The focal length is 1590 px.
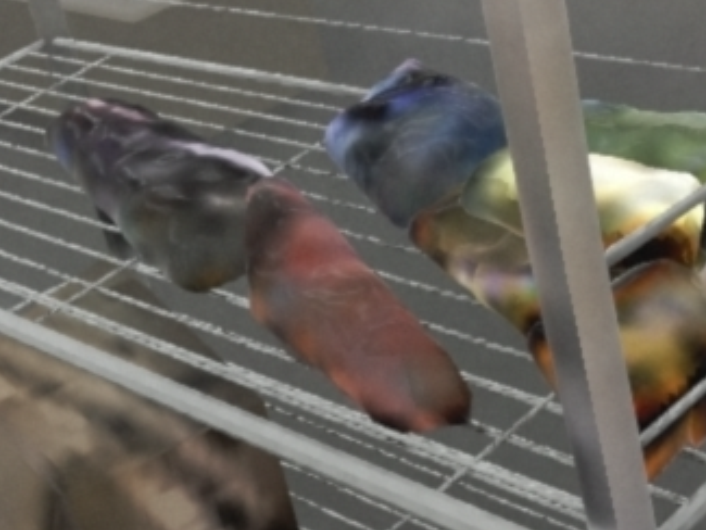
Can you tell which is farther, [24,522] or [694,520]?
[24,522]

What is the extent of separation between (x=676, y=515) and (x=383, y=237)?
3.480ft

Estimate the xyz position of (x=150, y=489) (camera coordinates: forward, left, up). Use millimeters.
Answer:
(884, 113, -126)

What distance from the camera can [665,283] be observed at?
0.550 metres

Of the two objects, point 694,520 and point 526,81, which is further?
point 694,520

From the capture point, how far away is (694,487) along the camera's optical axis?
3.780 feet

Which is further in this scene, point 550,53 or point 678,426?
point 678,426

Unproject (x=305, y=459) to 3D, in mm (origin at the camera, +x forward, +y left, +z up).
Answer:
(589, 18, -72)

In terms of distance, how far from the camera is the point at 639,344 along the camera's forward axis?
1.738ft

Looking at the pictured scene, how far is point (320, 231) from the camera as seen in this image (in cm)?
63.8

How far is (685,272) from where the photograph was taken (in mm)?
557

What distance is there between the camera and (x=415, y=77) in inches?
30.56

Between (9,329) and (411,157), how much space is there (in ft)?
0.658

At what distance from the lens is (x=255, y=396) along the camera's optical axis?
0.909 m

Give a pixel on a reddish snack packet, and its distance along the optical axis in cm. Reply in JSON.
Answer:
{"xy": [389, 379], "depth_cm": 57.1}

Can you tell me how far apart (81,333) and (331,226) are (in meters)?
0.404

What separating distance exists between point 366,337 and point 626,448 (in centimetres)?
13.4

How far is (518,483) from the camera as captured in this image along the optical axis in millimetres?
510
